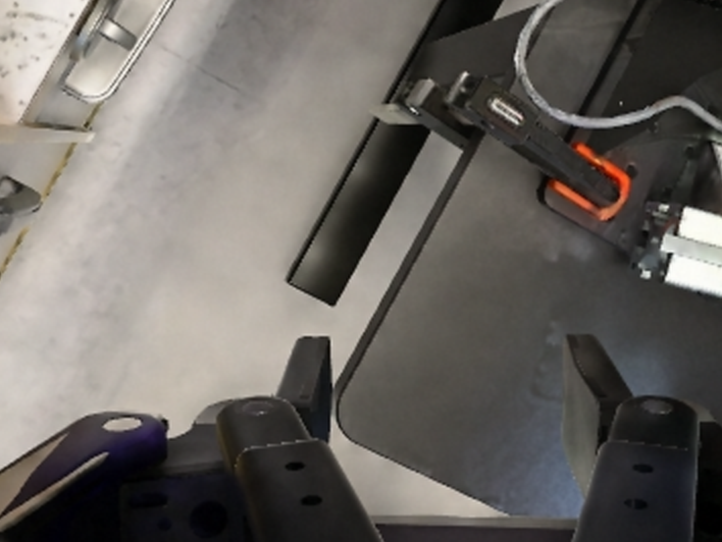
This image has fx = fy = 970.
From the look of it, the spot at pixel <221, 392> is 120.6 cm from the camera.
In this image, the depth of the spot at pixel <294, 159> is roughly 118.5 cm.
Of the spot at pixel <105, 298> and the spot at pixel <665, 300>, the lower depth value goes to the spot at pixel <665, 300>.
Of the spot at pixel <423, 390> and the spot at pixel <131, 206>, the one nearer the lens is the spot at pixel <423, 390>.
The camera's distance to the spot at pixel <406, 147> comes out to 117.4 cm.
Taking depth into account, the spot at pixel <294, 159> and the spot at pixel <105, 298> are 27.8 cm apart.
